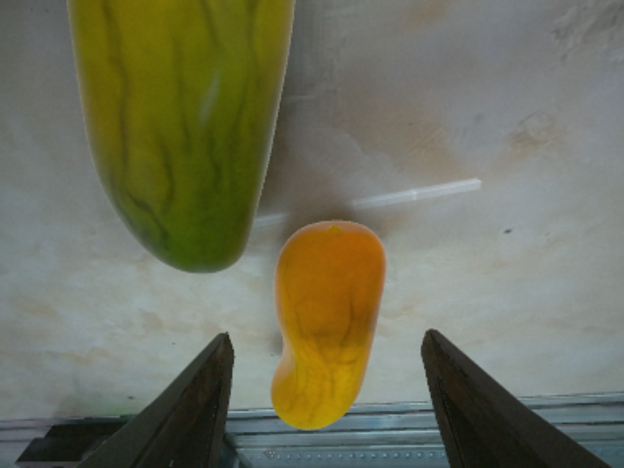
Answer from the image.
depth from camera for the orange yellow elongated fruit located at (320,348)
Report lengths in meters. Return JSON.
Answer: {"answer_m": 0.097}
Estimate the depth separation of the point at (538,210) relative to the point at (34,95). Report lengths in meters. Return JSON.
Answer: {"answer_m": 0.022}
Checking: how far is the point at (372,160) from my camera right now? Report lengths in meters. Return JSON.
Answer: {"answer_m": 0.100}
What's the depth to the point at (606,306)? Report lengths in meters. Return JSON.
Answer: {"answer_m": 0.139}
